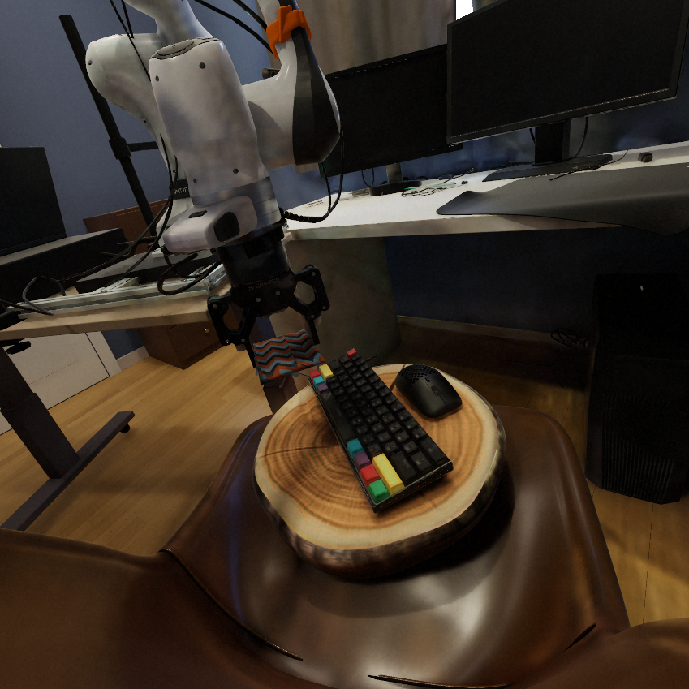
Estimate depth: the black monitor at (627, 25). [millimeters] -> Its depth is about 784 millimeters.
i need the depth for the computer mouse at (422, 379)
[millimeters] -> It's 535 millimeters away.
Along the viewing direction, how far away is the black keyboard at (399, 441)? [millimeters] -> Around 453 millimeters.
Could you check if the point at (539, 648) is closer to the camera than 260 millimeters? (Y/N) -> N
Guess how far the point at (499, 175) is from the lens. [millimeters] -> I'd estimate 1100 millimeters.
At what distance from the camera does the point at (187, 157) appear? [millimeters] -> Maybe 326 millimeters.
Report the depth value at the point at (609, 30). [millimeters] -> It's about 807 millimeters away.
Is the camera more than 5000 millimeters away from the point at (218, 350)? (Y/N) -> N
